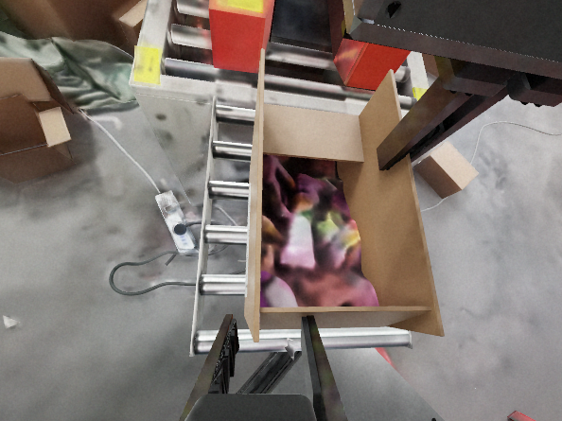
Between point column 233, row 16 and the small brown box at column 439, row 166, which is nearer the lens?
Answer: Point column 233, row 16
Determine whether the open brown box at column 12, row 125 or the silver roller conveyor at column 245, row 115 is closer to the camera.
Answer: The silver roller conveyor
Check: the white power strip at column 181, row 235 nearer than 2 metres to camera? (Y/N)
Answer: Y
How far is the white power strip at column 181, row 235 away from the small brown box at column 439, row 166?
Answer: 1.089 metres
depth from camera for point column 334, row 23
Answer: 0.446 metres
